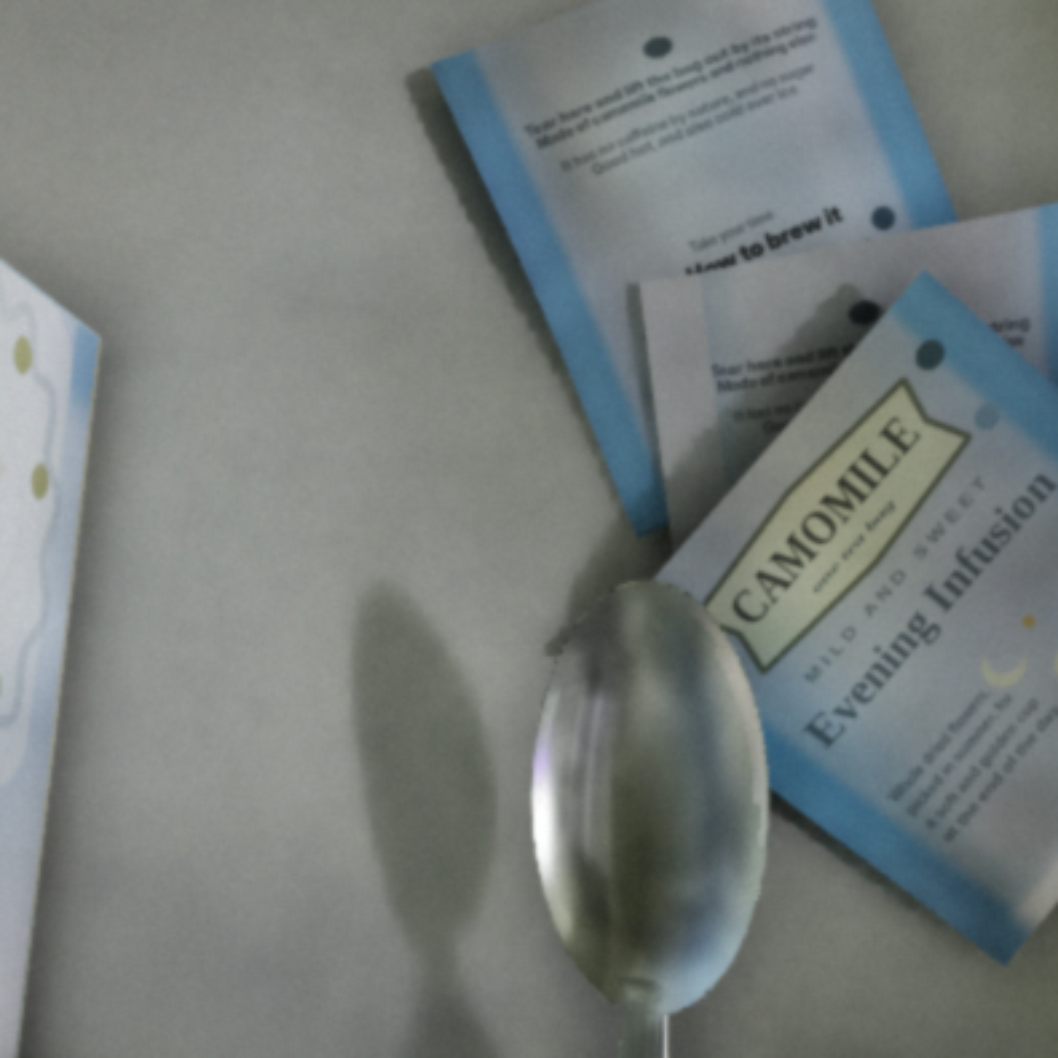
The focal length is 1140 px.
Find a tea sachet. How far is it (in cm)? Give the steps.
Position in the image: (617, 135)
Edges: (538, 299), (923, 130)
Size in the image = sqrt((923 - 538)^2 + (299 - 130)^2) = 420 px
True size ≈ 6.4 cm
Distance = focal length * true size / size in the image = 1140 * 6.4 / 420 = 17.4 cm
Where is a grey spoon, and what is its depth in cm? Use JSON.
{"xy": [625, 863], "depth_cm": 14.7}
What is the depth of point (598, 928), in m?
0.15
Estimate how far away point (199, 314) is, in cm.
17.2
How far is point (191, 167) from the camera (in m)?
0.17
